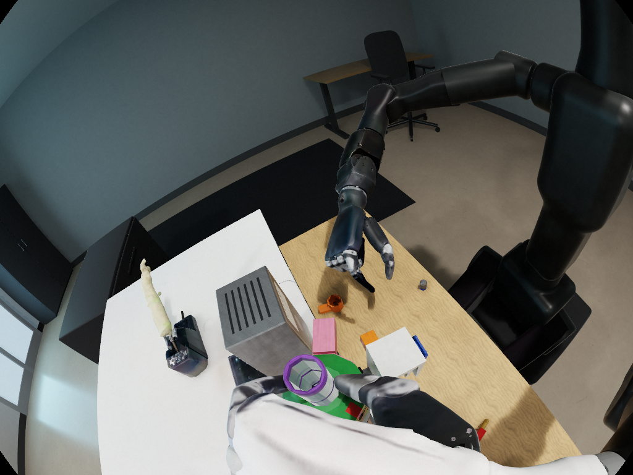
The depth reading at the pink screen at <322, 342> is 19.5 centimetres.
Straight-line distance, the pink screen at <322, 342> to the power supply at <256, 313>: 19.0 centimetres.
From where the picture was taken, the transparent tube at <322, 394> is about 13.0 centimetres away.
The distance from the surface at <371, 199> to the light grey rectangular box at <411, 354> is 188.6 centimetres.
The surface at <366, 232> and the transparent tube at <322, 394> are 34.2 centimetres apart.
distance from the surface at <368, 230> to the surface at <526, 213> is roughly 172.5 centimetres
